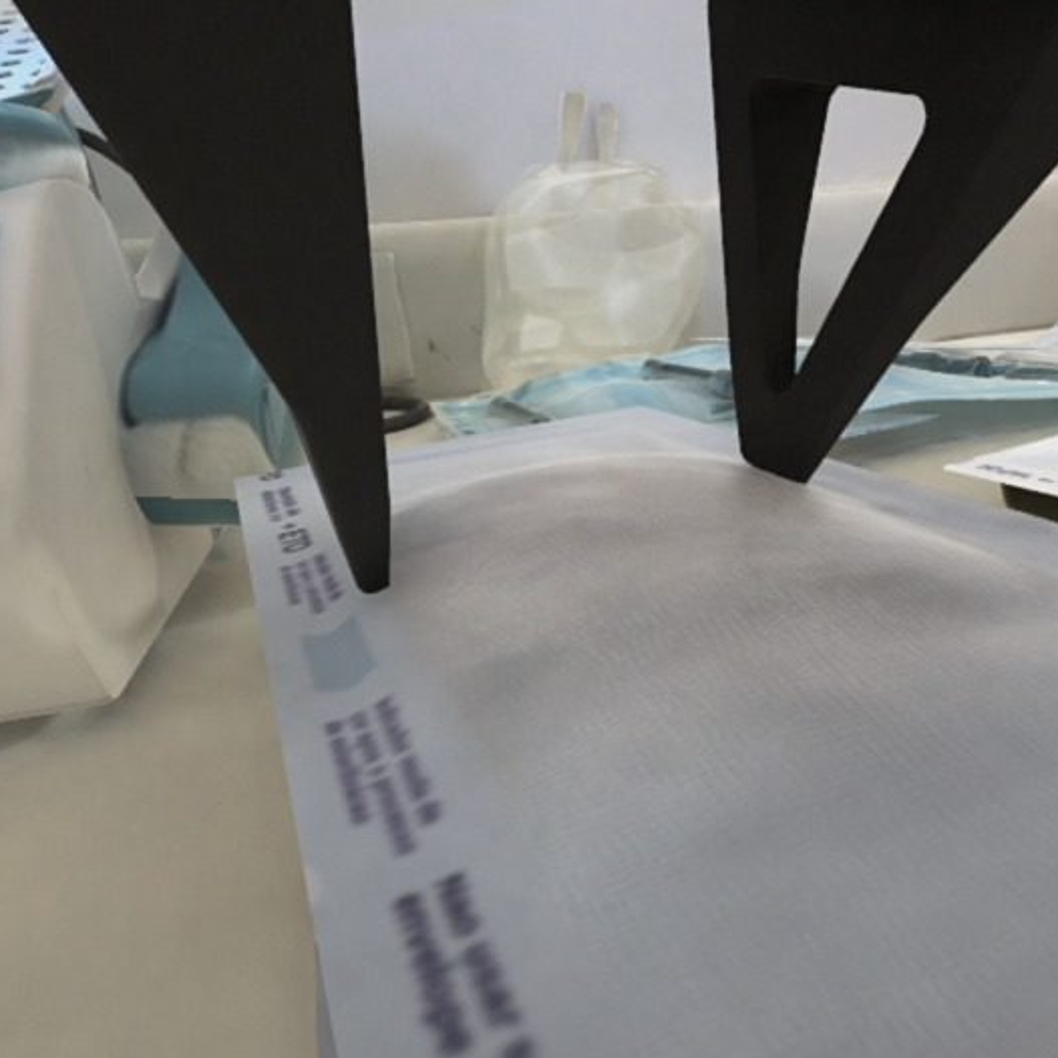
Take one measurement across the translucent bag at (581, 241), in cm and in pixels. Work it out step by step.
Actual size ≈ 12.9 cm
Edge pixels: (485, 241), (701, 241)
Size in pixels = 701 − 485 = 216 px
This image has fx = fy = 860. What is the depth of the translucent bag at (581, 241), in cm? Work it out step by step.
Distance from the camera = focal length × actual size ÷ size in pixels = 860 × 12.9 ÷ 216 = 51.4 cm
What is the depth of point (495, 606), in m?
0.094
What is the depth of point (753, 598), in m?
0.087
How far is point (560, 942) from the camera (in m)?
0.054
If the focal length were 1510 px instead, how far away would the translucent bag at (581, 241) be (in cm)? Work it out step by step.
Distance from the camera = focal length × actual size ÷ size in pixels = 1510 × 12.9 ÷ 216 = 90.2 cm
